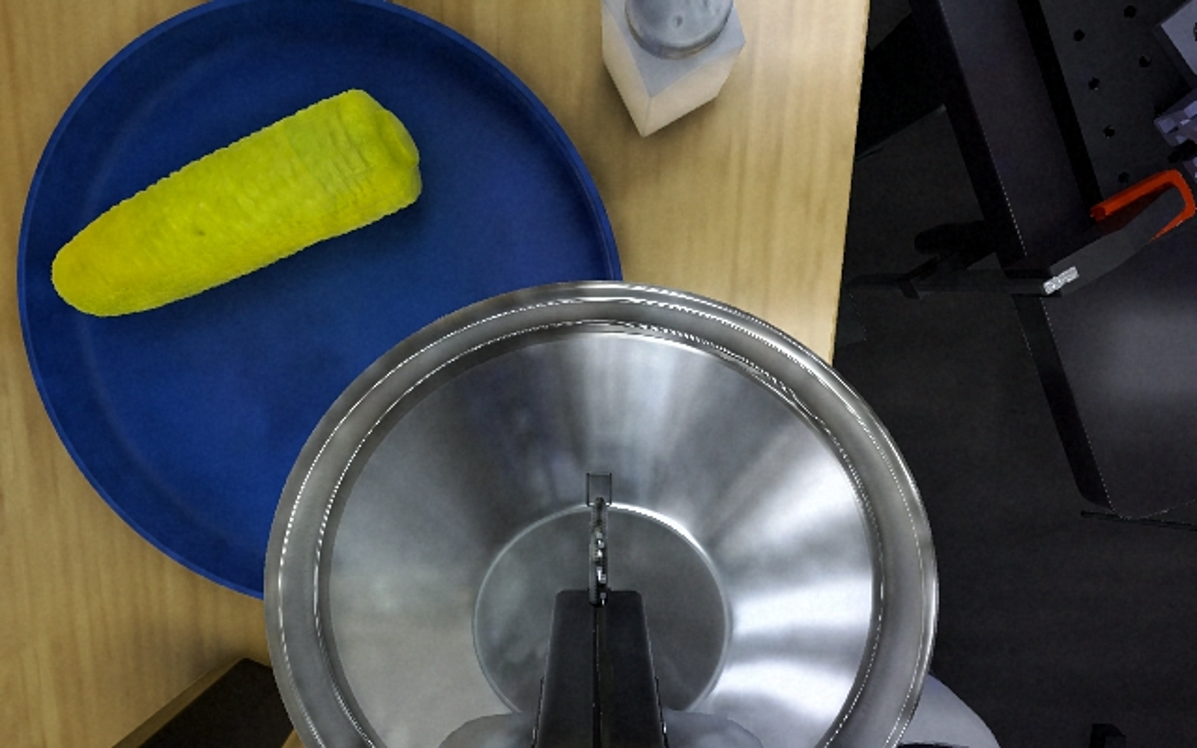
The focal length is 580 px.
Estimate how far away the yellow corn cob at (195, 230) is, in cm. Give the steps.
Real span ≈ 14.6 cm
Edge pixels: (58, 294), (409, 132)
Span in pixels = sqrt((409 - 58)^2 + (294 - 132)^2) = 387 px
Depth = focal length * real span / span in pixels = 580 * 14.6 / 387 = 21.9 cm
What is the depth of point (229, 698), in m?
0.252
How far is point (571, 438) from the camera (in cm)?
10.2
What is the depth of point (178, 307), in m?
0.251
